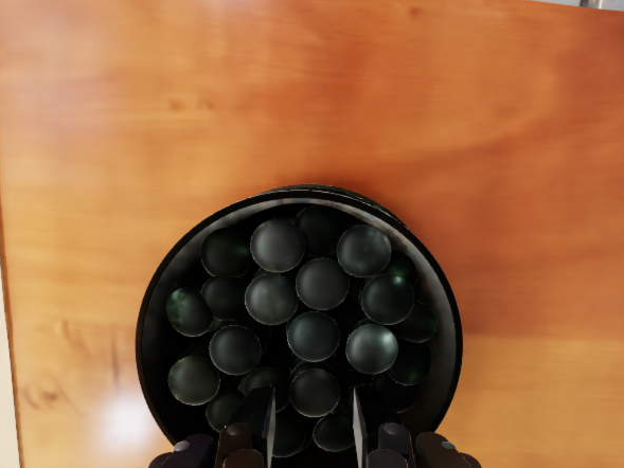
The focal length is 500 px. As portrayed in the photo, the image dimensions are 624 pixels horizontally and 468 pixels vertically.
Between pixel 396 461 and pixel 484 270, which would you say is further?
pixel 484 270

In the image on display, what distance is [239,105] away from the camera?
0.23 meters

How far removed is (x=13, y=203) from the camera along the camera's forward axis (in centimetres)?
24.0

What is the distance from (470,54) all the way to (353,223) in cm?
10.0

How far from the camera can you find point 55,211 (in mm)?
241

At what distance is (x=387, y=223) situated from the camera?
0.18 meters

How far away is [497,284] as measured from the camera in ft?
0.82

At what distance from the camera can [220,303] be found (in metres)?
0.20

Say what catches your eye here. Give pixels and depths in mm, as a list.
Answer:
- black go stone (315, 290): 191 mm

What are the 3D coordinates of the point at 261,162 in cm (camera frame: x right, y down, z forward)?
(-2.4, -3.4, 23.7)

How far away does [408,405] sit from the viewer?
208 mm

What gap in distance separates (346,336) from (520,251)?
0.10m

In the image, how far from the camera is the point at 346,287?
0.637ft

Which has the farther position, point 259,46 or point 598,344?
point 598,344

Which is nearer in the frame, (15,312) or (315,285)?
(315,285)

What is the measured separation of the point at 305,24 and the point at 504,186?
0.12m

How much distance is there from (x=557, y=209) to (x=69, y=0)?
0.25 metres

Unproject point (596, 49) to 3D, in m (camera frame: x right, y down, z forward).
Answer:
(0.130, -0.084, 0.227)
